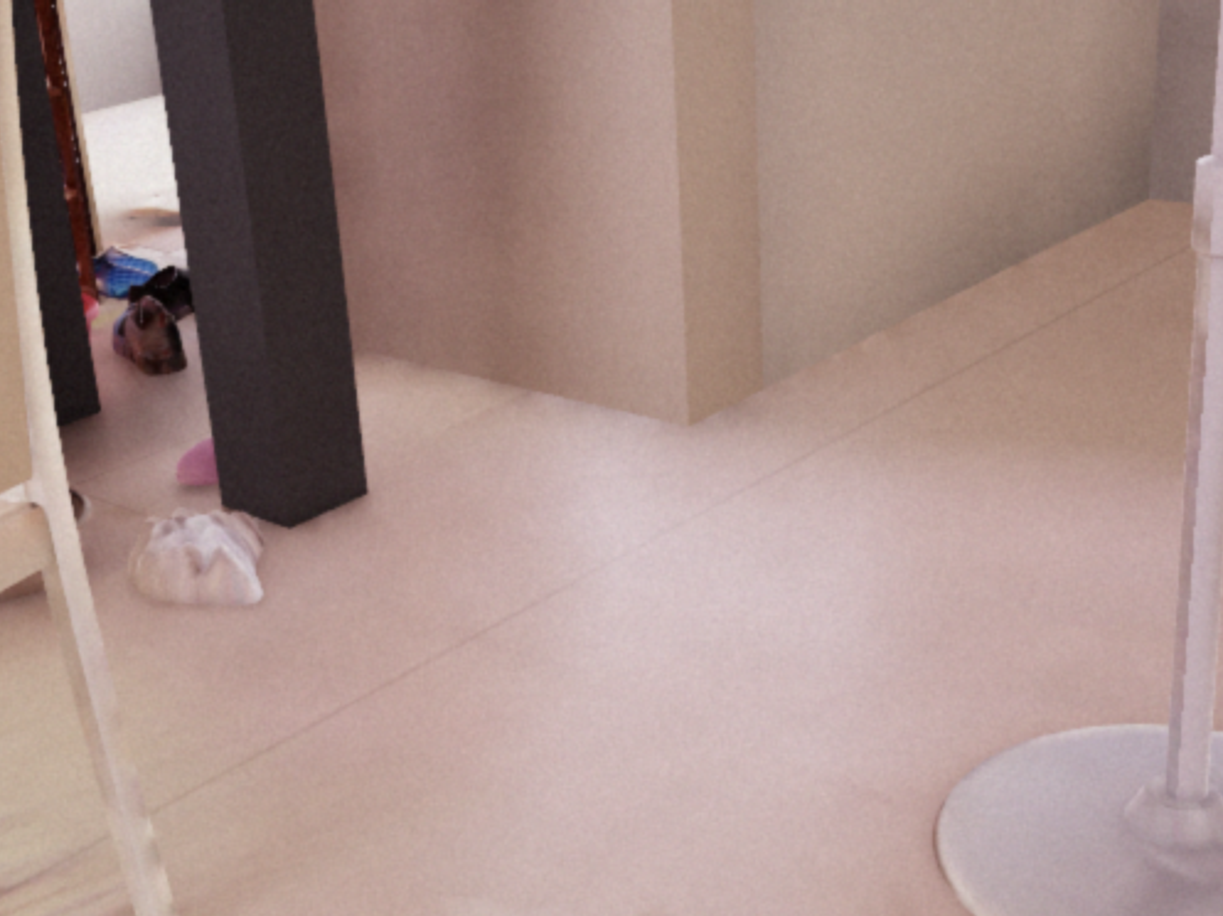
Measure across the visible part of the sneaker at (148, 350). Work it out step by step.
True size ≈ 12.9 cm
Endpoints: (137, 303), (155, 376)
Size in the image = √((155 − 137)² + (376 − 303)²) = 75 px
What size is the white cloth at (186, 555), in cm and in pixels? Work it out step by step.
True size ≈ 15.8 cm
Endpoints: (130, 553), (257, 559)
Size in the image = √((257 − 130)² + (559 − 553)²) = 127 px
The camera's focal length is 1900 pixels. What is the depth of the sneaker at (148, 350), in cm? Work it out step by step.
Depth = focal length × true size / size in the image = 1900 × 12.9 / 75 = 326.8 cm
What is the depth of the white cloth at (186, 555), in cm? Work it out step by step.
Depth = focal length × true size / size in the image = 1900 × 15.8 / 127 = 236.4 cm
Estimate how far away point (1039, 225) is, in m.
3.290
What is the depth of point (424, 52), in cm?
280.8
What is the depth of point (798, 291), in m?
2.806
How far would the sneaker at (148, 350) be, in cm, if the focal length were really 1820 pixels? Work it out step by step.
Depth = focal length × true size / size in the image = 1820 × 12.9 / 75 = 313.0 cm
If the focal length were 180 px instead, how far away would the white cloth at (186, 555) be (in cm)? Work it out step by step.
Depth = focal length × true size / size in the image = 180 × 15.8 / 127 = 22.4 cm
